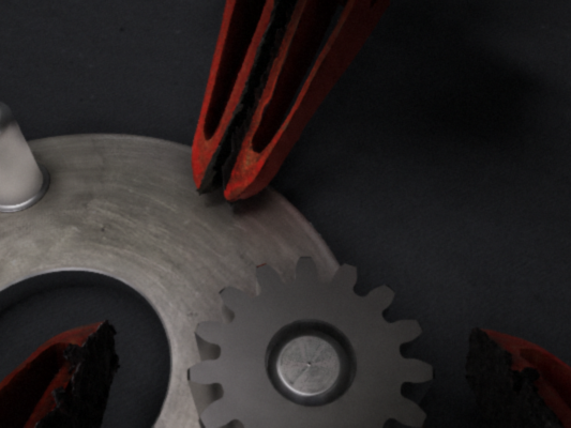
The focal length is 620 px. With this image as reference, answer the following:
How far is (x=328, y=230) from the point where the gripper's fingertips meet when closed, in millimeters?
59

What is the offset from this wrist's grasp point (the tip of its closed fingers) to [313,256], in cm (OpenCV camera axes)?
(0.5, -1.6, 3.9)

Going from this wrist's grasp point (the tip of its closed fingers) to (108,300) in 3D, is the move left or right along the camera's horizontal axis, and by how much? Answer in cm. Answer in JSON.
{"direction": "left", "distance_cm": 4.4}

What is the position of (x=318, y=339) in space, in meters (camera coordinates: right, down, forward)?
(0.006, 0.022, 0.108)

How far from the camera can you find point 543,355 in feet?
0.314

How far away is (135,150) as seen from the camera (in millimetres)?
165

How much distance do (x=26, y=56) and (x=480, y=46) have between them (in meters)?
0.149

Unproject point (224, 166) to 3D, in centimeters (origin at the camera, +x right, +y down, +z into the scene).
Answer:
(-1.4, -1.1, 14.3)

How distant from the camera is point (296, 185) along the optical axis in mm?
170

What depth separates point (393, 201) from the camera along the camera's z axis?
0.550 feet

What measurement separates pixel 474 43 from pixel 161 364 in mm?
145

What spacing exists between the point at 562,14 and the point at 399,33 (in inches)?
2.31

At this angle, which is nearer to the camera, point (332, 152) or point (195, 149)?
point (195, 149)

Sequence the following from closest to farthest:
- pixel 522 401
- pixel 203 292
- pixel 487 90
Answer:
pixel 522 401 < pixel 203 292 < pixel 487 90

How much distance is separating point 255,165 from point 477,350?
6.5 centimetres

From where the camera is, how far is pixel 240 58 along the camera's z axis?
0.151 metres

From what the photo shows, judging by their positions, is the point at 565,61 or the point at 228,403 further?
the point at 565,61

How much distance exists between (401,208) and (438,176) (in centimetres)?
1.6

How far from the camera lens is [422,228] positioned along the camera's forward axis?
16.3cm

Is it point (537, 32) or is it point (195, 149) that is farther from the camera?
point (537, 32)

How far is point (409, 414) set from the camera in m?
0.101

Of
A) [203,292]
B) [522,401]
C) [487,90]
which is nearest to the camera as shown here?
[522,401]

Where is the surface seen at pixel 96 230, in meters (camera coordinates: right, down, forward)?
(-0.046, 0.004, 0.150)

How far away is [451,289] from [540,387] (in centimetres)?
7.0

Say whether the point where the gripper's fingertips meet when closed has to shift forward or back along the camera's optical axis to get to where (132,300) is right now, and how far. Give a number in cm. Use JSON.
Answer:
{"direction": "forward", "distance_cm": 4.0}

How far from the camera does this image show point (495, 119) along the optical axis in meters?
0.186

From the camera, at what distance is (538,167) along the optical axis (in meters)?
0.176
